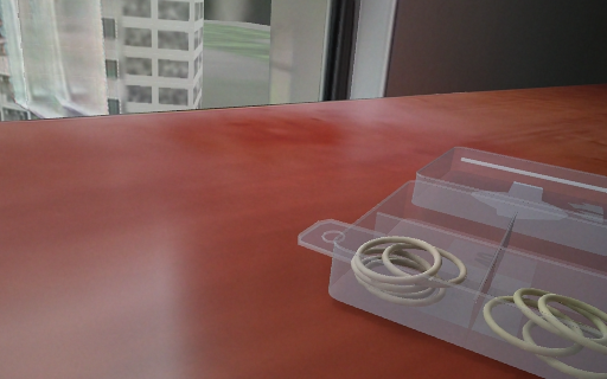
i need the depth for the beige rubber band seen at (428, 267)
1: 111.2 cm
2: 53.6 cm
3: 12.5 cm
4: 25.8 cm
3

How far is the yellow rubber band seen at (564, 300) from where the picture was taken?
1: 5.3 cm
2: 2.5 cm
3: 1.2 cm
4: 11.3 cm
4

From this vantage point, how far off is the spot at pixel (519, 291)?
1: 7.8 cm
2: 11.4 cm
2

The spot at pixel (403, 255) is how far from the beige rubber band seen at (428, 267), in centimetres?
0.8 cm

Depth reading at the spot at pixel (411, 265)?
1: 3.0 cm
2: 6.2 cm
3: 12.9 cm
3

